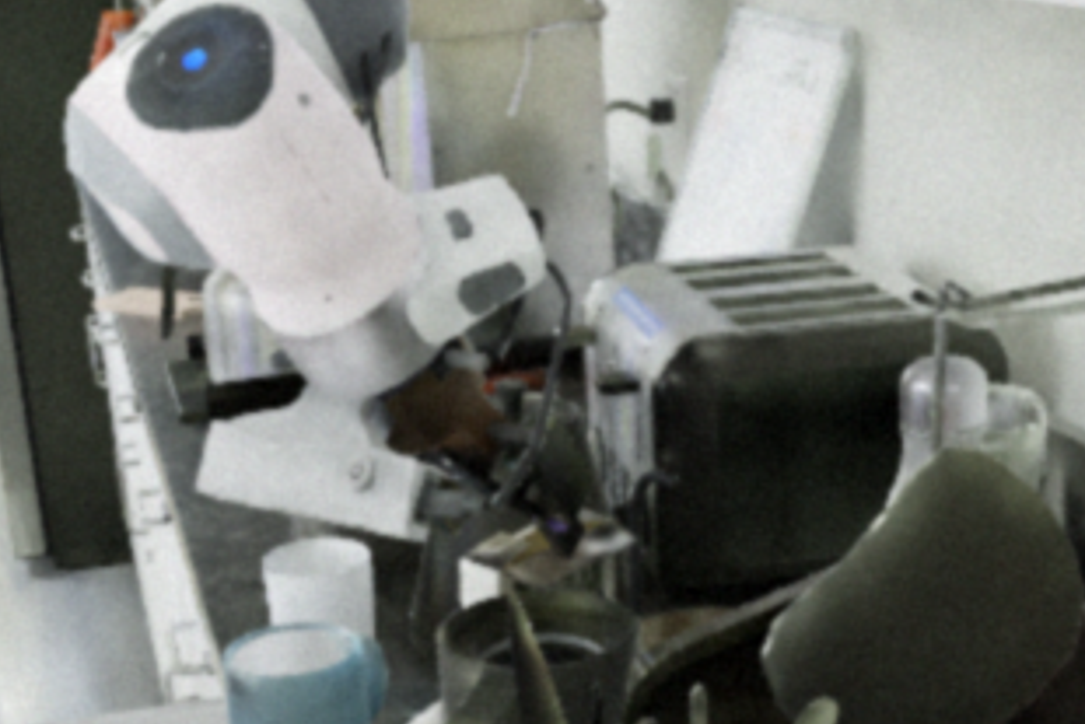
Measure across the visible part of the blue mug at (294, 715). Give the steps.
Physical size ≈ 9.0 cm
Edges: (227, 715), (378, 715)
Size in pixels = 378 - 227 = 151 px
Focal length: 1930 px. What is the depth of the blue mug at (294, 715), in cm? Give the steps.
Depth = focal length * physical size / size in pixels = 1930 * 9.0 / 151 = 115.0 cm
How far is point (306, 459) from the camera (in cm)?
89.9
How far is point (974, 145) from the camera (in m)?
1.436
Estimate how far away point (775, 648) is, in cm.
74.1
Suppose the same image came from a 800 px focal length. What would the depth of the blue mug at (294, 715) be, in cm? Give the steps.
Depth = focal length * physical size / size in pixels = 800 * 9.0 / 151 = 47.7 cm
